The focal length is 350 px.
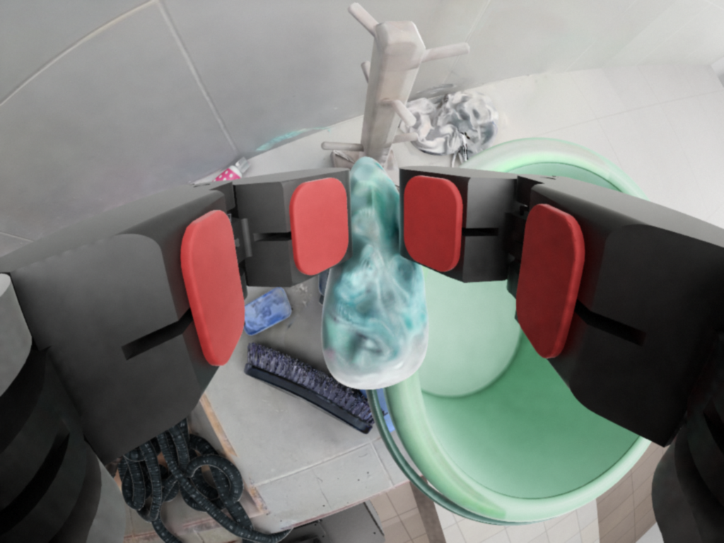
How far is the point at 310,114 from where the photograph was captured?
1.468 ft

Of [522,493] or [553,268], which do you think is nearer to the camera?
[553,268]

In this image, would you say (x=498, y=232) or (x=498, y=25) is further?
(x=498, y=25)

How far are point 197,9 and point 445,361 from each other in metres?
0.514

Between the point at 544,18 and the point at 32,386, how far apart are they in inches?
23.80

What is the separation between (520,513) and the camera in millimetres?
196

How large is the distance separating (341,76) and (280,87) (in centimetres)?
8.1

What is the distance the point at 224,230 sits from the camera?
0.079 m

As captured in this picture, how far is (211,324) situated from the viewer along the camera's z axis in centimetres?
6.9

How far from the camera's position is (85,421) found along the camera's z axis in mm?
44

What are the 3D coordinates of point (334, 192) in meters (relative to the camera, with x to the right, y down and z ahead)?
(-0.010, -0.030, 0.128)

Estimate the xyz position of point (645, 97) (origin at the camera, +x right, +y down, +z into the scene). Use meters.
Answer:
(0.754, -0.461, 0.617)

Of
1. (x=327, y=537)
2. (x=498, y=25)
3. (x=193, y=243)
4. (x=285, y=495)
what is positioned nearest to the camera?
(x=193, y=243)

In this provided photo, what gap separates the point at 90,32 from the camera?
15.8cm

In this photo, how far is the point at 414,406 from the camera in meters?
0.199

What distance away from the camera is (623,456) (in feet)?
0.708

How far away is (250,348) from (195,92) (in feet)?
1.056
